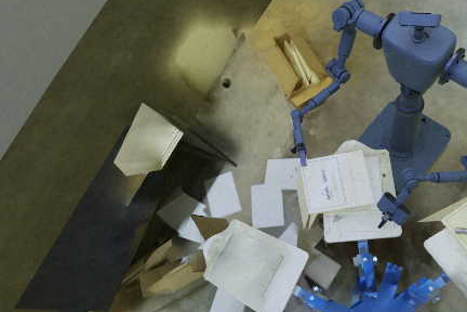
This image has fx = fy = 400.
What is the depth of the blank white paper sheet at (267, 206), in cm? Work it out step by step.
True size ≈ 31.8 cm
Edges: (266, 187), (268, 226)
Size in the image = √((268 - 266)² + (226 - 187)²) = 39 px
Distance from the camera = focal length × true size / size in the image = 400 × 31.8 / 39 = 326.2 cm
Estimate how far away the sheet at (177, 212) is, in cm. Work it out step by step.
True size ≈ 28.9 cm
Edges: (168, 223), (192, 197)
Size in the image = √((192 - 168)² + (223 - 197)²) = 35 px
Distance from the camera = focal length × true size / size in the image = 400 × 28.9 / 35 = 330.3 cm
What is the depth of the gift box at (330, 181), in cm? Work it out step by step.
True size ≈ 29.5 cm
Edges: (325, 156), (337, 210)
Size in the image = √((337 - 325)² + (210 - 156)²) = 55 px
Distance from the camera = focal length × true size / size in the image = 400 × 29.5 / 55 = 214.5 cm
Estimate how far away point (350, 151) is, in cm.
218.0
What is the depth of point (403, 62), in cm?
175.8
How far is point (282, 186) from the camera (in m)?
3.193
